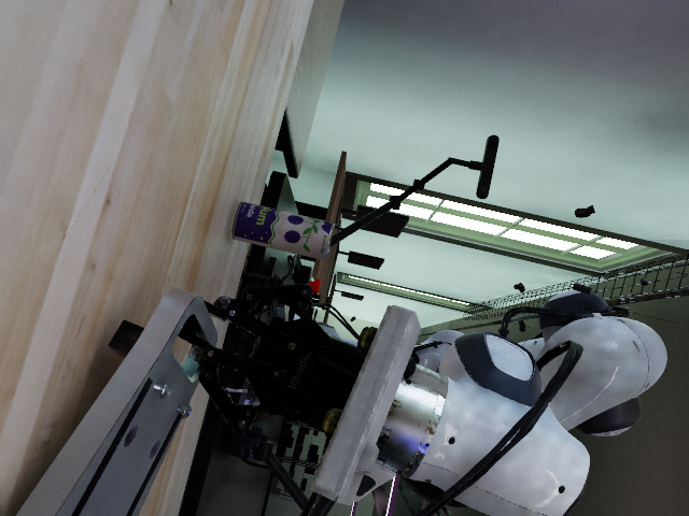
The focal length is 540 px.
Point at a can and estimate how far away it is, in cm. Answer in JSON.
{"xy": [314, 235], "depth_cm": 71.5}
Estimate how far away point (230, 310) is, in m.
0.453
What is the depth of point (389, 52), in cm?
211.8
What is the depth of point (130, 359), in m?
0.380
